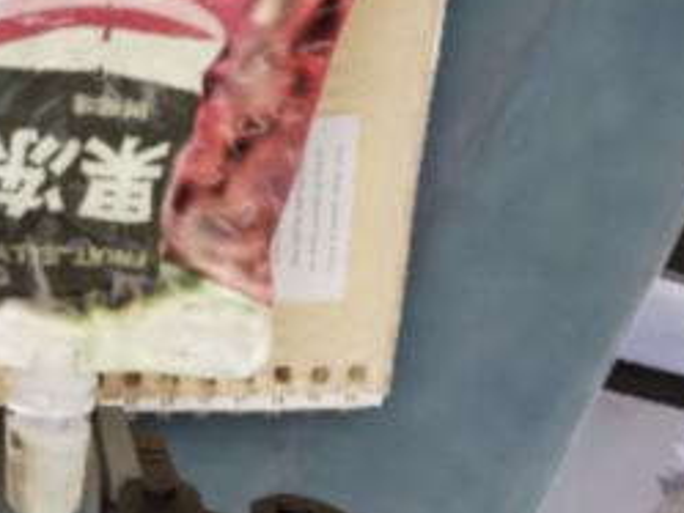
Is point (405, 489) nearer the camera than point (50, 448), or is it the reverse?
point (50, 448)
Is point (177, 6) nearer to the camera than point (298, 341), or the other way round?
point (177, 6)
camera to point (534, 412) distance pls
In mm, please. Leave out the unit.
223
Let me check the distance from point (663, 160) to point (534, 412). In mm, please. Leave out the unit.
63
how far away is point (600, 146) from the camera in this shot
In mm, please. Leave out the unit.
213
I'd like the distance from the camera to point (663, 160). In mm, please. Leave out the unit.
219
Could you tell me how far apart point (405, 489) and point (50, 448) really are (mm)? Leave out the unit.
109
